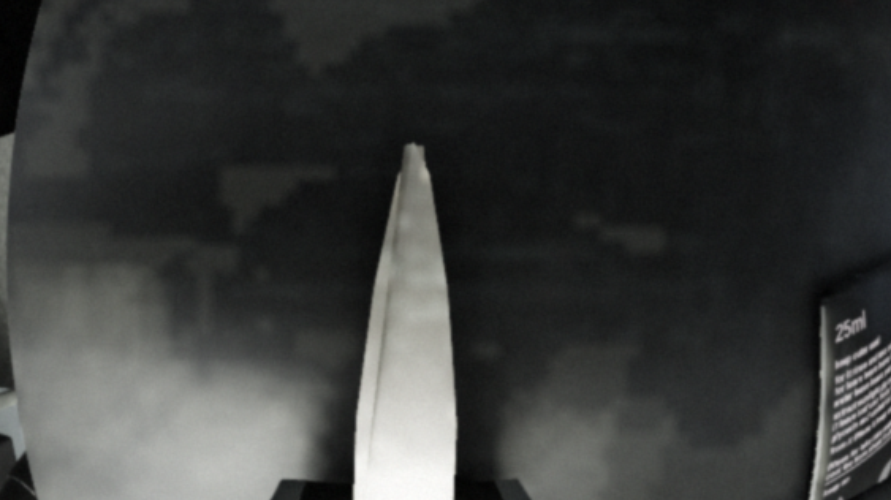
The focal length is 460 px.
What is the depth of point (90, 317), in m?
0.09
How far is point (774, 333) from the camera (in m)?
0.09
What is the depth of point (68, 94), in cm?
9.0
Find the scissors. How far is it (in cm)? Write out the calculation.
Position in the image: (399, 456)
Edge pixels: (362, 375), (453, 375)
Span in the image = 453 - 362 = 91 px
True span ≈ 1.4 cm
Depth = focal length * true span / span in the image = 460 * 1.4 / 91 = 7.1 cm
